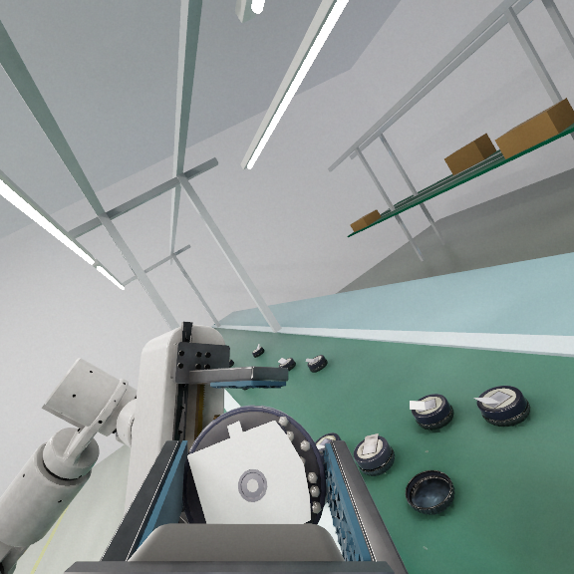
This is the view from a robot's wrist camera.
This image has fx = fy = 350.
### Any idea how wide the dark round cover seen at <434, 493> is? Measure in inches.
2.2 inches

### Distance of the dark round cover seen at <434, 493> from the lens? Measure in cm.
40.5 centimetres

